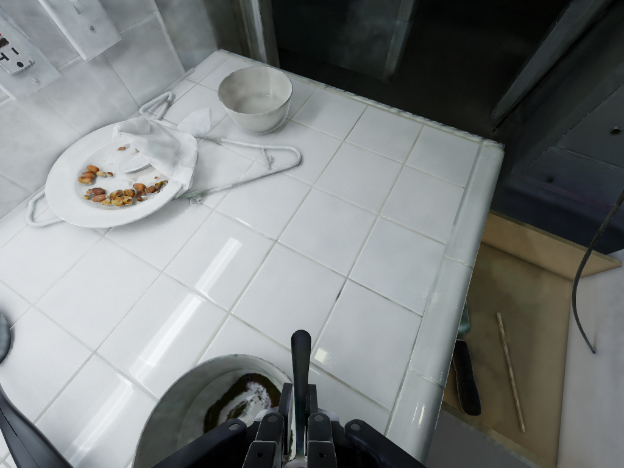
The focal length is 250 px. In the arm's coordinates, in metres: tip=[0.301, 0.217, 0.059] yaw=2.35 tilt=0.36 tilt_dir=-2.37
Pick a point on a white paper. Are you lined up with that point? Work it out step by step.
White paper: at (178, 147)
Where the gripper would land: (303, 382)
Offset right in the image ~ -0.191 m
Offset up in the image ~ 0.303 m
Image right, in the arm's axes = (cos(yaw), sin(yaw)) = (cos(2.35), sin(2.35)) = (-0.703, 0.711)
Image up, in the arm's axes = (-sin(yaw), cos(yaw)) = (-0.711, -0.703)
Move = offset right * image right + offset up * image up = -0.191 * (-0.703, 0.711) + 0.303 * (-0.711, -0.703) = (-0.081, -0.349) m
Goal = tip + move = (0.301, 0.217) + (-0.081, -0.349) = (0.220, -0.132) m
Distance to move = sqrt((-0.081)**2 + (-0.349)**2) = 0.358 m
Lined up (within 0.02 m)? 0.358 >= 0.02, so no
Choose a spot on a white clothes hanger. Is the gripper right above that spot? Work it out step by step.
White clothes hanger: at (261, 147)
Where the gripper would land: (303, 382)
Offset right in the image ~ -0.080 m
Offset up in the image ~ 0.349 m
Image right, in the arm's axes = (cos(yaw), sin(yaw)) = (cos(2.35), sin(2.35)) = (-0.703, 0.711)
Image up, in the arm's axes = (-sin(yaw), cos(yaw)) = (-0.711, -0.703)
Move = offset right * image right + offset up * image up = -0.080 * (-0.703, 0.711) + 0.349 * (-0.711, -0.703) = (-0.192, -0.302) m
Goal = tip + move = (0.301, 0.217) + (-0.192, -0.302) = (0.109, -0.085) m
Distance to move = sqrt((-0.192)**2 + (-0.302)**2) = 0.358 m
Lined up (within 0.02 m)? 0.358 >= 0.02, so no
